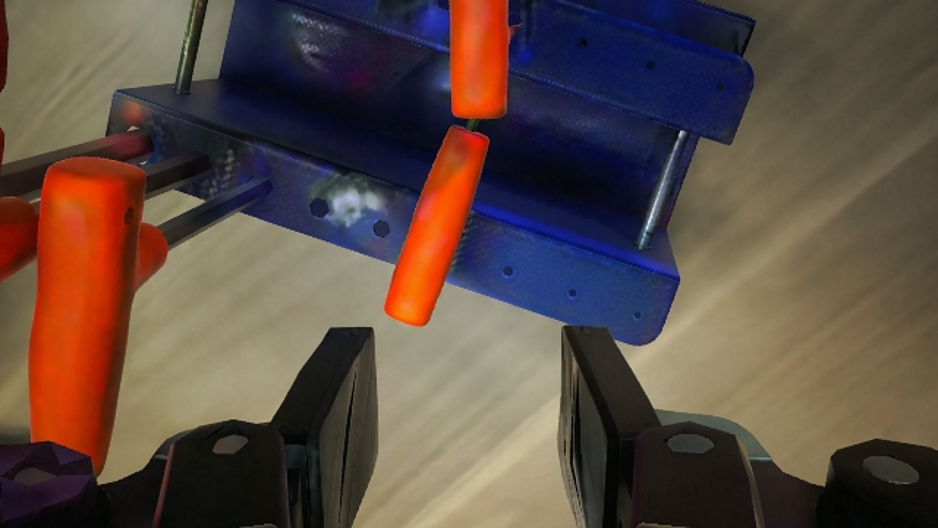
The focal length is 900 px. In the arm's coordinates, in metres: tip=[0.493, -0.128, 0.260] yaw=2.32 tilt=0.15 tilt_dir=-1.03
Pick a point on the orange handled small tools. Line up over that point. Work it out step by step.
Orange handled small tools: at (475, 34)
Going straight down, the gripper lands at: (552, 173)
Gap right in the image ≈ -0.012 m
Gap up in the image ≈ 0.053 m
Image right, in the arm's axes = (cos(yaw), sin(yaw)) = (cos(2.32), sin(2.32)) = (-0.681, 0.732)
Image up, in the arm's axes = (-sin(yaw), cos(yaw)) = (-0.732, -0.681)
Move = gap right × image right + gap up × image up = -0.012 × (-0.681, 0.732) + 0.053 × (-0.732, -0.681) = (-0.031, -0.045) m
Goal = tip + move = (0.493, -0.128) + (-0.031, -0.045) = (0.462, -0.173) m
Distance to move = √((-0.031)² + (-0.045)²) = 0.055 m
Lined up to begin with (within 0.02 m)? 0.055 ≥ 0.02, so no
